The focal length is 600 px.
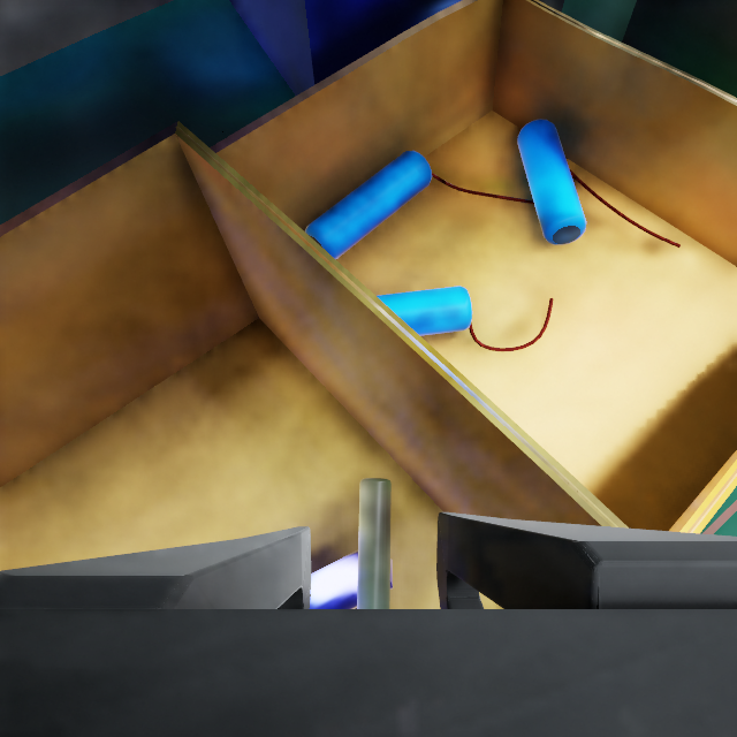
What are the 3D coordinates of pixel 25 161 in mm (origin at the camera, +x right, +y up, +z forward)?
(-151, 91, 266)

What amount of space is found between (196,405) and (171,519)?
0.04 meters

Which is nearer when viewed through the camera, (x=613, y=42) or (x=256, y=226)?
(x=256, y=226)

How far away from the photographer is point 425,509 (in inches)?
7.44

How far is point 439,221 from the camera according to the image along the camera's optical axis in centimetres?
24.1

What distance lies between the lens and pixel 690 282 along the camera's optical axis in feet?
0.74

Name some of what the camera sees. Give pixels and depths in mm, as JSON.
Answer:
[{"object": "blue battery", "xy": [542, 147], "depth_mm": 237}]

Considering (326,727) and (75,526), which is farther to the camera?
(75,526)

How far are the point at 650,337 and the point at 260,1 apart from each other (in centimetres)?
21.7

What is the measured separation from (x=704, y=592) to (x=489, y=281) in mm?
188

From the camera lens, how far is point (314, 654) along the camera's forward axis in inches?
1.66

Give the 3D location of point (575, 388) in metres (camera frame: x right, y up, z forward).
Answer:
(0.071, -0.007, 0.207)

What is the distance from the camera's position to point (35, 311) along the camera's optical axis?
0.558 feet

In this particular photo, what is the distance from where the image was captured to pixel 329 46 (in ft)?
0.78

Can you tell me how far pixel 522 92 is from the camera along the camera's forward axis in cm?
25.0

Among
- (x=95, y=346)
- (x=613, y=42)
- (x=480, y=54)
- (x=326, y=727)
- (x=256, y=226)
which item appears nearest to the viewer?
(x=326, y=727)

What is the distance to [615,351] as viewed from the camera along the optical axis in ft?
0.70

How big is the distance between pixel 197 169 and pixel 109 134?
0.13 m
